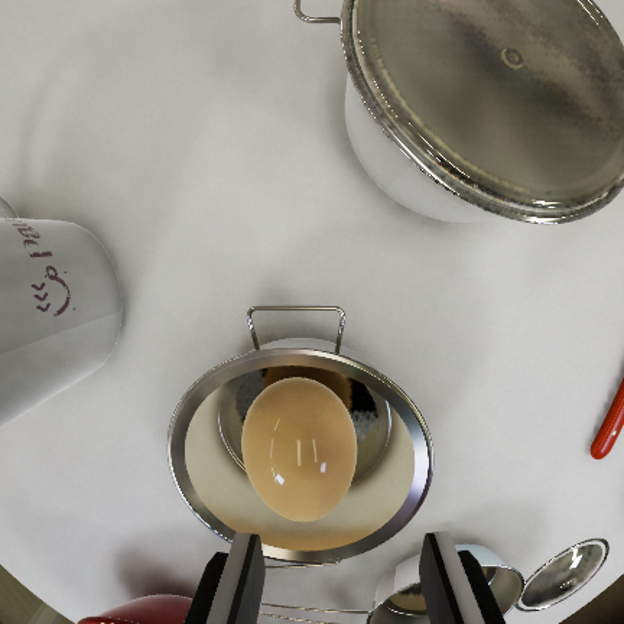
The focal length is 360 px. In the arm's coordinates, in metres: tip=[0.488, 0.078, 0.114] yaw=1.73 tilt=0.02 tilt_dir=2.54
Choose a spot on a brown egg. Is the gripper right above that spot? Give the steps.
Brown egg: pixel (289, 462)
Where the gripper would land: (339, 491)
Gap right in the picture: about -0.016 m
Gap up in the picture: about 0.019 m
Picture right, in the arm's axes = (cos(yaw), sin(yaw)) = (cos(1.73), sin(1.73)) = (-0.159, 0.987)
Picture up, in the arm's axes = (-sin(yaw), cos(yaw)) = (-0.987, -0.159)
Move = gap right * picture right + gap up * picture up = -0.016 * (-0.159, 0.987) + 0.019 * (-0.987, -0.159) = (-0.016, -0.019) m
Goal = tip + move = (0.488, 0.078) + (-0.016, -0.019) = (0.472, 0.059) m
Distance to move = sqrt((-0.016)^2 + (-0.019)^2) = 0.025 m
Lined up (within 0.02 m)? 0.025 >= 0.02, so no
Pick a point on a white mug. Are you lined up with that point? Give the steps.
White mug: pixel (36, 288)
Where the gripper would land: (339, 491)
Gap right in the picture: about -0.100 m
Gap up in the picture: about 0.078 m
Picture right, in the arm's axes = (cos(yaw), sin(yaw)) = (cos(1.73), sin(1.73)) = (-0.159, 0.987)
Picture up, in the arm's axes = (-sin(yaw), cos(yaw)) = (-0.987, -0.159)
Move = gap right * picture right + gap up * picture up = -0.100 * (-0.159, 0.987) + 0.078 * (-0.987, -0.159) = (-0.061, -0.111) m
Goal = tip + move = (0.488, 0.078) + (-0.061, -0.111) = (0.427, -0.033) m
Distance to move = sqrt((-0.061)^2 + (-0.111)^2) = 0.127 m
Lined up (within 0.02 m)? 0.127 >= 0.02, so no
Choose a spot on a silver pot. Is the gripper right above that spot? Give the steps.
Silver pot: pixel (379, 146)
Where the gripper would land: (339, 491)
Gap right in the picture: about 0.012 m
Gap up in the picture: about 0.118 m
Picture right, in the arm's axes = (cos(yaw), sin(yaw)) = (cos(1.73), sin(1.73)) = (-0.159, 0.987)
Picture up, in the arm's axes = (-sin(yaw), cos(yaw)) = (-0.987, -0.159)
Move = gap right * picture right + gap up * picture up = 0.012 * (-0.159, 0.987) + 0.118 * (-0.987, -0.159) = (-0.118, -0.007) m
Goal = tip + move = (0.488, 0.078) + (-0.118, -0.007) = (0.370, 0.071) m
Distance to move = sqrt((-0.118)^2 + (-0.007)^2) = 0.118 m
Lined up (within 0.02 m)? 0.118 >= 0.02, so no
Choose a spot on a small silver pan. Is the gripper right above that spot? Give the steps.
Small silver pan: pixel (390, 605)
Where the gripper would land: (339, 491)
Gap right in the picture: about 0.037 m
Gap up in the picture: about -0.144 m
Picture right, in the arm's axes = (cos(yaw), sin(yaw)) = (cos(1.73), sin(1.73)) = (-0.159, 0.987)
Picture up, in the arm's axes = (-sin(yaw), cos(yaw)) = (-0.987, -0.159)
Move = gap right * picture right + gap up * picture up = 0.037 * (-0.159, 0.987) + (-0.144) * (-0.987, -0.159) = (0.136, 0.059) m
Goal = tip + move = (0.488, 0.078) + (0.136, 0.059) = (0.624, 0.137) m
Distance to move = sqrt(0.136^2 + 0.059^2) = 0.148 m
Lined up (within 0.02 m)? 0.148 >= 0.02, so no
